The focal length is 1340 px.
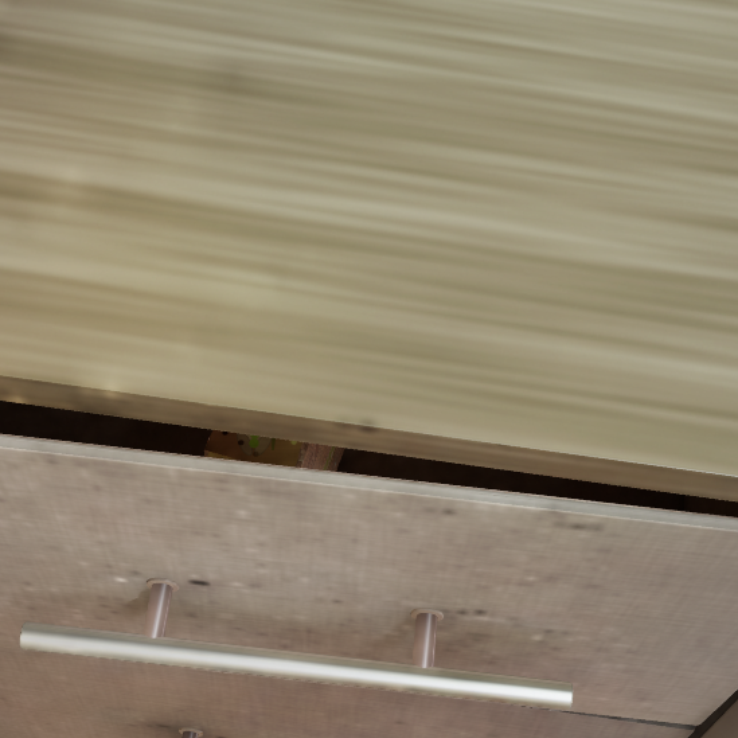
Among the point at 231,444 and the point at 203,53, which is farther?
the point at 231,444

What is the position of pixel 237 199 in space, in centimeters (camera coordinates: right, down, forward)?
(-4.1, -5.2, 41.9)

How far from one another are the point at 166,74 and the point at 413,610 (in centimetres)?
20.3

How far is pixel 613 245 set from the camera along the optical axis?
0.420 metres

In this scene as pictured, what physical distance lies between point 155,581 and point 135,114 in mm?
162

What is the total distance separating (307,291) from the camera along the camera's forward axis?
0.402 m

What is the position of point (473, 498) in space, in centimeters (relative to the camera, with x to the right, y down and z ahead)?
(3.1, 3.8, 39.7)

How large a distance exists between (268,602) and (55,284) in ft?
0.501

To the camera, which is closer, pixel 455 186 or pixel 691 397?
pixel 691 397

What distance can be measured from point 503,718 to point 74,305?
29.9 centimetres

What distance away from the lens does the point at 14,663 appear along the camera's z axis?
605 millimetres

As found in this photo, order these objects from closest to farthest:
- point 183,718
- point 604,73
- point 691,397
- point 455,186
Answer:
point 691,397 → point 455,186 → point 604,73 → point 183,718

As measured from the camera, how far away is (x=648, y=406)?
389 mm

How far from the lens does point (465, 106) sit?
1.465 feet

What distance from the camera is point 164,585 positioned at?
1.562ft

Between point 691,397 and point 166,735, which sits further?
point 166,735

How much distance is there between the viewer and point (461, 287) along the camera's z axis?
40.7 cm

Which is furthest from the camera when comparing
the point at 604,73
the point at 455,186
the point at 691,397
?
the point at 604,73

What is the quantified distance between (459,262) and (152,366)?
99mm

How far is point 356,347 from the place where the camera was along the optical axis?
0.393m

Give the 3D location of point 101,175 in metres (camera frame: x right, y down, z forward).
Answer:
(-0.083, -0.060, 0.420)

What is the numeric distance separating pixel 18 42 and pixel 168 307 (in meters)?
0.118

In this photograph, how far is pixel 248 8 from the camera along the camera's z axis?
1.519 feet
